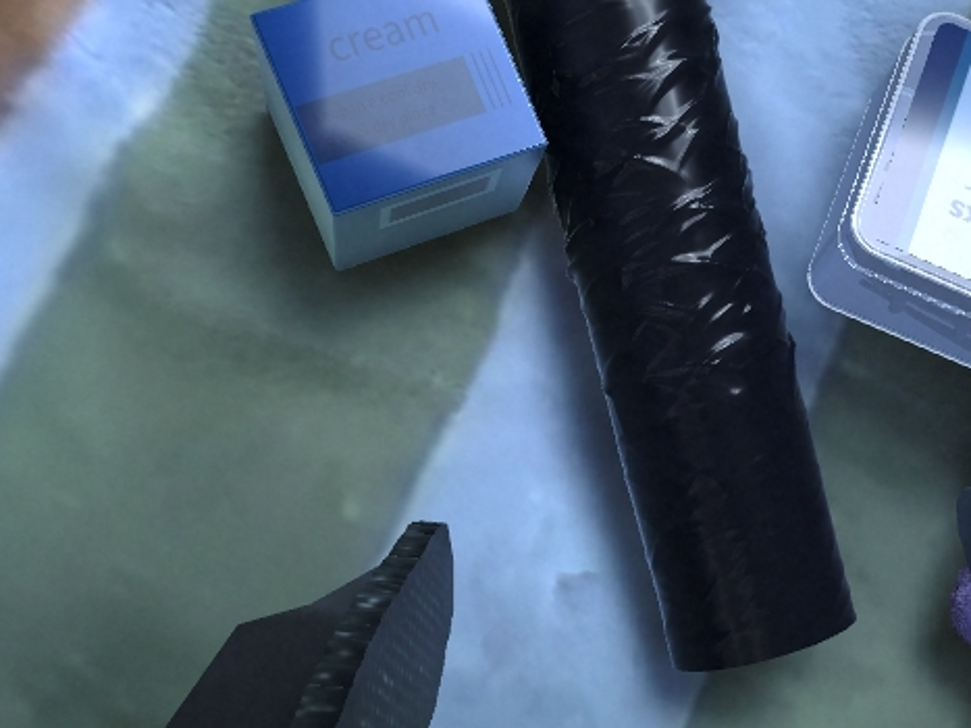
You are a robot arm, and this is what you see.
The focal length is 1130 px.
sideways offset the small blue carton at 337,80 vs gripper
Left by 0.055 m.
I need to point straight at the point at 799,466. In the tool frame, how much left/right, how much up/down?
Right by 0.024 m, down by 0.016 m.
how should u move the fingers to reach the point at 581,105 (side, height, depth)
Left by 0.017 m, up by 0.049 m, forward by 0.086 m.
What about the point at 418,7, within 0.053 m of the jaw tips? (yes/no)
No.
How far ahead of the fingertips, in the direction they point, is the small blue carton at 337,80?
0.064 m.
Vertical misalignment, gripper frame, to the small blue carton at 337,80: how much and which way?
Up by 0.053 m.
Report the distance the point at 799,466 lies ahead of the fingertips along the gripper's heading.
0.074 m.
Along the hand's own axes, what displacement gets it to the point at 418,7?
Left by 0.043 m, up by 0.065 m, forward by 0.072 m.
